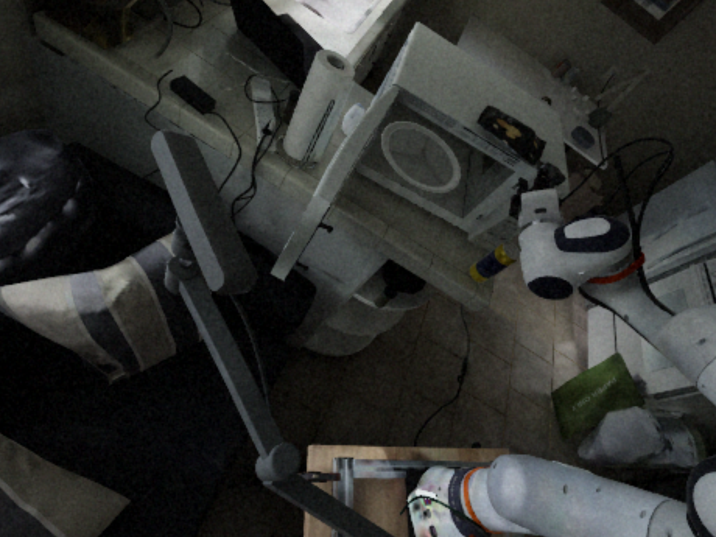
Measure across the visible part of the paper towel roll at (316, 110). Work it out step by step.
Physical size ≈ 10.6 cm
Edge pixels: (297, 101), (337, 120)
Size in the image = √((337 - 297)² + (120 - 101)²) = 44 px
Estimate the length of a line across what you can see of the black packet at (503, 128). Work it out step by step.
Physical size ≈ 18.0 cm
Edge pixels: (481, 115), (542, 153)
Size in the image = √((542 - 481)² + (153 - 115)²) = 72 px
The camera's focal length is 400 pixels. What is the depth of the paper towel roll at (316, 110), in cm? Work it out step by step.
Depth = focal length · physical size / size in the image = 400 · 10.6 / 44 = 96.4 cm
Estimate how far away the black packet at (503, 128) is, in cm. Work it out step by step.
Depth = focal length · physical size / size in the image = 400 · 18.0 / 72 = 100.0 cm
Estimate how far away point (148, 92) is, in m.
1.000
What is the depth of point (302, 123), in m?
0.983
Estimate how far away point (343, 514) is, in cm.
41.4
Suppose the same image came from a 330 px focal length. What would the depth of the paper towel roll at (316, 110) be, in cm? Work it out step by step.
Depth = focal length · physical size / size in the image = 330 · 10.6 / 44 = 79.5 cm
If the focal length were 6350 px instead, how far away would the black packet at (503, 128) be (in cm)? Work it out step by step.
Depth = focal length · physical size / size in the image = 6350 · 18.0 / 72 = 1587.5 cm
